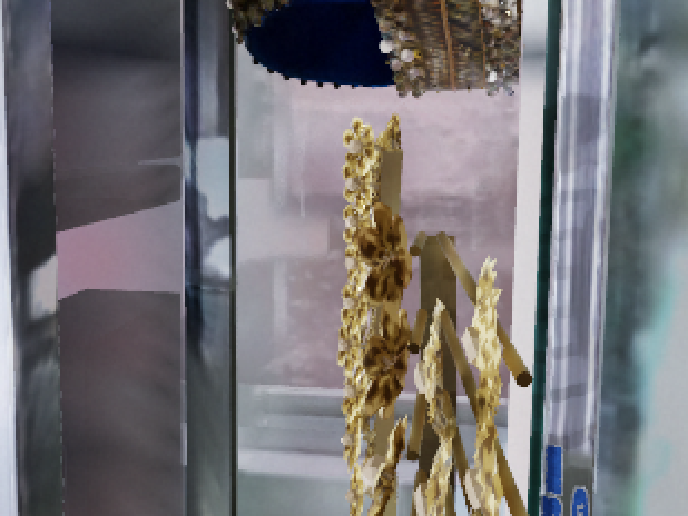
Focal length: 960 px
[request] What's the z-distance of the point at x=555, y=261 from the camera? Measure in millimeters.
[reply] Roughly 402 mm from the viewpoint.
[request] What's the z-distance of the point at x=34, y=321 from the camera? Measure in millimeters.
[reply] Roughly 431 mm from the viewpoint.
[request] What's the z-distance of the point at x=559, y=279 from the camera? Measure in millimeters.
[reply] Roughly 402 mm from the viewpoint.
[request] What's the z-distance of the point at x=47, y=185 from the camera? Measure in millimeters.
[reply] Roughly 439 mm from the viewpoint.
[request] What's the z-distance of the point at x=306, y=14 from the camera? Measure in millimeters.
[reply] Roughly 683 mm from the viewpoint.
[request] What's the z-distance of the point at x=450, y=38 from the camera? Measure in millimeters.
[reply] Roughly 569 mm from the viewpoint.
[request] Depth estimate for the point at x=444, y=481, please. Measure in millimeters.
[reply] It's roughly 138 mm from the lens.
